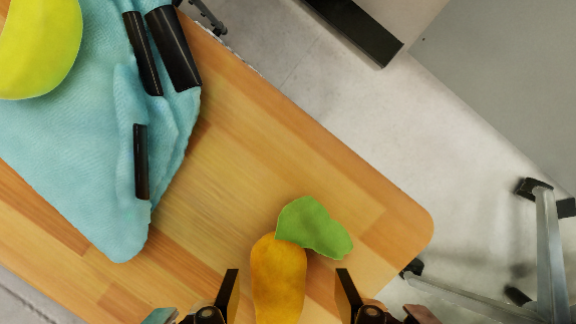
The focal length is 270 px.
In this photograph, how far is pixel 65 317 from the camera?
210 millimetres

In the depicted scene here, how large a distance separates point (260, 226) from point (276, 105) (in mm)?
87

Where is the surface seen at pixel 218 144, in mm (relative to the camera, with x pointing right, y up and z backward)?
(-49, 12, -185)

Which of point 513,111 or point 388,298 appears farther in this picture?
point 388,298

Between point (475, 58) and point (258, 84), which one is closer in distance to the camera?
point (258, 84)

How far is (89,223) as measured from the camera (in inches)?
7.21

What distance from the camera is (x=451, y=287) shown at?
2.347 ft

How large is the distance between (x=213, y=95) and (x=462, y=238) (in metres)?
0.876

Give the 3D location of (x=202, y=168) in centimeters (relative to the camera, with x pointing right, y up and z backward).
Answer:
(-6.2, -0.4, -18.8)

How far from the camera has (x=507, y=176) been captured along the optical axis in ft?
2.494

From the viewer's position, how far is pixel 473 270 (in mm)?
818

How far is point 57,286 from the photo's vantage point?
211mm

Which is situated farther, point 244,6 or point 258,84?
point 244,6

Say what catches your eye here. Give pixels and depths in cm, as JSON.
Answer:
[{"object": "yellow banana", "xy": [37, 46], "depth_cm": 13.7}, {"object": "orange carrot", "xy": [311, 227], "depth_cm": 18.2}, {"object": "office chair", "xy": [549, 314], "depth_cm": 66.0}]

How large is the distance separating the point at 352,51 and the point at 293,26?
16.9cm

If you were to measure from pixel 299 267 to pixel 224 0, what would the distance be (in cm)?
73.9

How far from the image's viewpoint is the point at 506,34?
0.689 meters

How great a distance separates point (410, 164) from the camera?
761 millimetres
